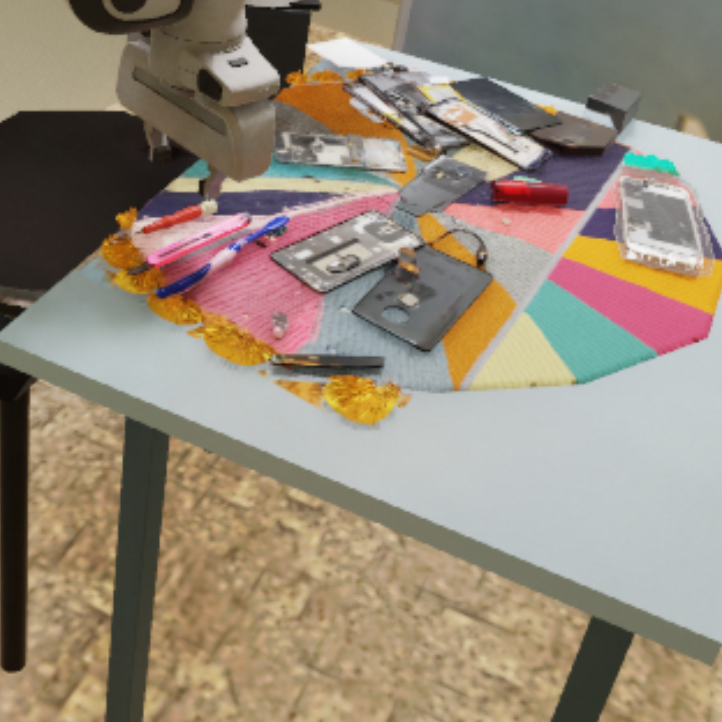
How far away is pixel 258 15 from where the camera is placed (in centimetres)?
164.0

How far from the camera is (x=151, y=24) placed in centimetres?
94.0

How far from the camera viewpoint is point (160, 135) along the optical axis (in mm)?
1126

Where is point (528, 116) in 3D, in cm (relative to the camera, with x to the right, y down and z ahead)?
(21.2, -30.8, 143.6)

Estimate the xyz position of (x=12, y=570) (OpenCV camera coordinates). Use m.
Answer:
(-0.434, 0.259, 1.439)

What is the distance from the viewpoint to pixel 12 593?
1.466 metres

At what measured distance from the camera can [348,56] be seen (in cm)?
153.2

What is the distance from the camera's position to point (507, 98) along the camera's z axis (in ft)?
4.850

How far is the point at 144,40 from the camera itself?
1078mm

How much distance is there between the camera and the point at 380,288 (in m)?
1.116
